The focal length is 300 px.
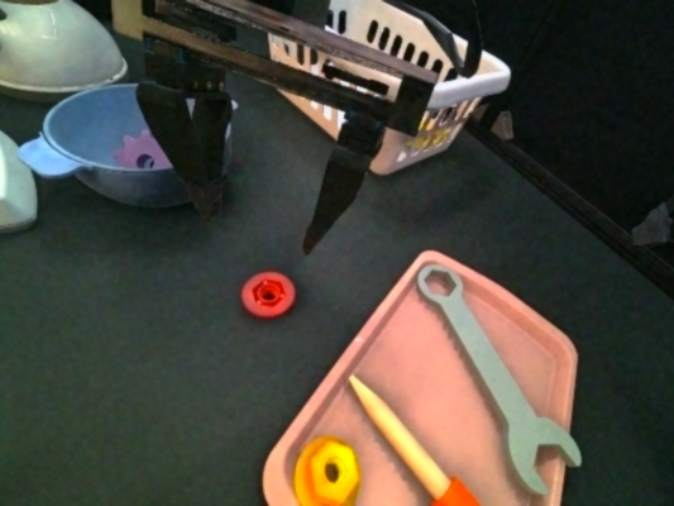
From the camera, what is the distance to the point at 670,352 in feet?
0.85

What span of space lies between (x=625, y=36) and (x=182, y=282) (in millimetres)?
493

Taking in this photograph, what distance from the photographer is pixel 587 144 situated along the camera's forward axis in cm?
34.8

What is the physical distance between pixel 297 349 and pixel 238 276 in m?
0.07

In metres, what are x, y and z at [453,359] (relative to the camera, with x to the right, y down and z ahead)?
(0.088, 0.080, 0.216)

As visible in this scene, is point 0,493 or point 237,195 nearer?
point 0,493

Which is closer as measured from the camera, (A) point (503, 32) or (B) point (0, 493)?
(B) point (0, 493)

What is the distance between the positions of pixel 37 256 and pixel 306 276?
181 mm

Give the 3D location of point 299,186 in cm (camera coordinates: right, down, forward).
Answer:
(-3.7, -6.8, 31.1)

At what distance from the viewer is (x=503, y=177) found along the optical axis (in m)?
0.40

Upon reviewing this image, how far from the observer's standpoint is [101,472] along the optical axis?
0.16m

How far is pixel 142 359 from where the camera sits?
0.626 feet

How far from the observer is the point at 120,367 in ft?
0.61

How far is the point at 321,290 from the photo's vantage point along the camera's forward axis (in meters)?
0.24

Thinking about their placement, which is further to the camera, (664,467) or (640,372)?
(640,372)

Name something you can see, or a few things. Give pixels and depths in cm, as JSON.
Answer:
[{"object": "toy wrench", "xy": [455, 314], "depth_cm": 22.7}, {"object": "toy nut", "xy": [305, 472], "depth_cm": 15.7}, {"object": "red ring", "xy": [248, 299], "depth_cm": 21.1}, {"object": "toy screwdriver", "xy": [433, 481], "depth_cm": 15.4}]

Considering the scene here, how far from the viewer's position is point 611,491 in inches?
7.12

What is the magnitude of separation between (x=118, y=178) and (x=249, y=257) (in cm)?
9.9
